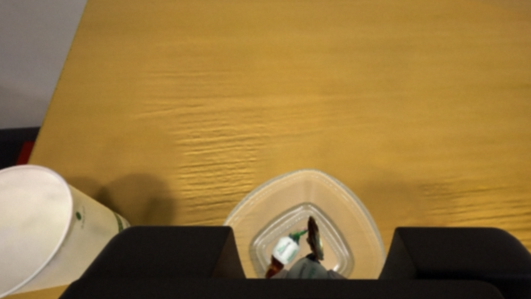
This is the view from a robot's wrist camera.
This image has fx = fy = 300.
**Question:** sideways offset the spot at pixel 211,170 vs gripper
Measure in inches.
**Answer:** left by 4.1

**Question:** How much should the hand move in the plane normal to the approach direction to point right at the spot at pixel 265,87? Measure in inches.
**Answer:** left by 2.0 and up by 1.1

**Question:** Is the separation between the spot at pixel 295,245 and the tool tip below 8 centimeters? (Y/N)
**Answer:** N

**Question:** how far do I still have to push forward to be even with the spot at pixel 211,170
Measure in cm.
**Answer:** 17.2

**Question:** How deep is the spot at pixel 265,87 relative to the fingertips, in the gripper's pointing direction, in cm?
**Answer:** 25.8

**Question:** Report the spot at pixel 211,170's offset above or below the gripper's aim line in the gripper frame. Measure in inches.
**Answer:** down by 1.7

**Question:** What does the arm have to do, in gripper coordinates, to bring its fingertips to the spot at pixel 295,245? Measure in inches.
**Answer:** left by 0.3, down by 3.0 and forward by 3.9

